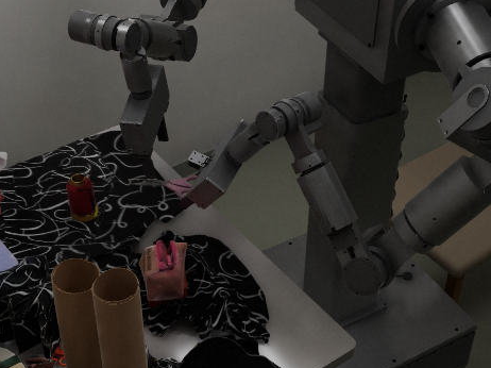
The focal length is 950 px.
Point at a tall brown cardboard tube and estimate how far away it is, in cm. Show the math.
Pixel: (111, 312)
Edge pixels: (102, 361), (146, 357)
Size in the image = sqrt((146 - 102)^2 + (361 - 357)^2) = 44 px
Physical size: about 6.8 cm
Depth = focal length * physical size / size in the image = 950 * 6.8 / 44 = 146.8 cm
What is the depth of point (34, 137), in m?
2.946
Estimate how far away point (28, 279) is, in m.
1.822
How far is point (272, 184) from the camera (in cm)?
347.8
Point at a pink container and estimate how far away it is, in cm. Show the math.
Pixel: (154, 264)
Edge pixels: (162, 240), (162, 299)
Size in the image = 299 - 240 = 59 px
Physical size: about 12.1 cm
Depth = focal length * physical size / size in the image = 950 * 12.1 / 59 = 194.8 cm
